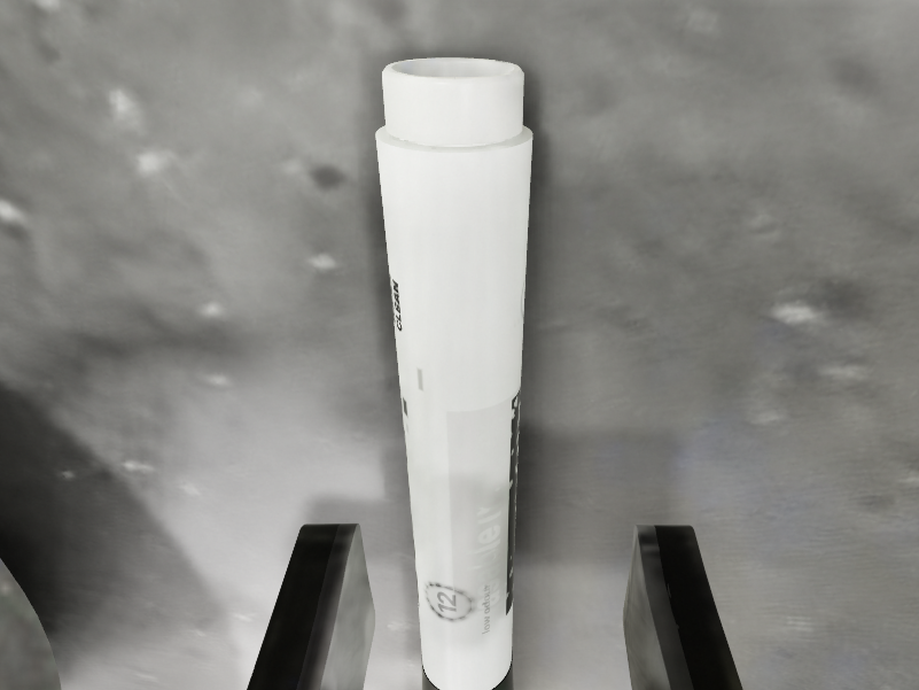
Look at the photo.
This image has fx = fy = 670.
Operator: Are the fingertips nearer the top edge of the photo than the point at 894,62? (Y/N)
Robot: N
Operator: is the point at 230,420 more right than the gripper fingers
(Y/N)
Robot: N
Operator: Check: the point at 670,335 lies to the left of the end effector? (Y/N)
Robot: N
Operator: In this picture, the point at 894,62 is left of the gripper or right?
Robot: right
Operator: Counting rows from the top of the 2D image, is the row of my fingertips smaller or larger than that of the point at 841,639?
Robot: smaller
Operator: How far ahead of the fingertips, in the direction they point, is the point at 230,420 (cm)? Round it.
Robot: 2
